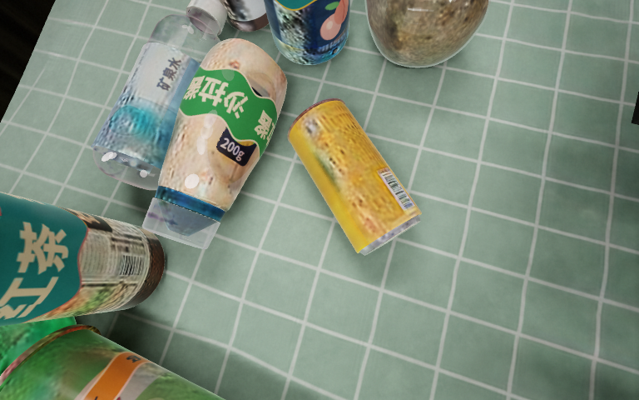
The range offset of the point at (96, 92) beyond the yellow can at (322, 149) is 0.08m.
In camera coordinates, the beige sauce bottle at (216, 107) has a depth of 0.20m.
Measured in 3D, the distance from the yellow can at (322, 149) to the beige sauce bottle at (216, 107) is 0.07m.
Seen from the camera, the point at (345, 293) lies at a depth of 0.22m.
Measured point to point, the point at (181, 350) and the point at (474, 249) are 0.22m apart.
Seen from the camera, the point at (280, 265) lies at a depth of 0.23m.
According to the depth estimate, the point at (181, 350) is 0.22m from the camera.
